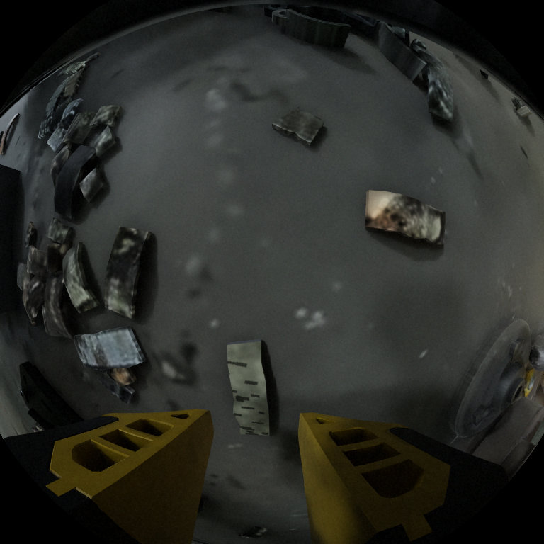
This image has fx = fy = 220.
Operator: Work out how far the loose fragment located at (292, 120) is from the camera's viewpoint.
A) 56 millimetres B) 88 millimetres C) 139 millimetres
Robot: B
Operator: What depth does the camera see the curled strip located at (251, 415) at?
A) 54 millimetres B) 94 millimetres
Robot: B
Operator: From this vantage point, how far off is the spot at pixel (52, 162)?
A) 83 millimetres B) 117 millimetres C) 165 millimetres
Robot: A
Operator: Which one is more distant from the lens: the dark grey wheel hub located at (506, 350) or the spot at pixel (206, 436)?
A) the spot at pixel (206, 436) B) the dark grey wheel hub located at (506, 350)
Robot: B
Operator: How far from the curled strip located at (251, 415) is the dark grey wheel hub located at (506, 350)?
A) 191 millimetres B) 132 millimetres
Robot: A
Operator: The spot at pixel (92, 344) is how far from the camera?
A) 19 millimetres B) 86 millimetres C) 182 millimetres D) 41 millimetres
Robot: B
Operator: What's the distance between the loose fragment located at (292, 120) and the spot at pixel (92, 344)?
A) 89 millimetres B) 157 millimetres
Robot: B
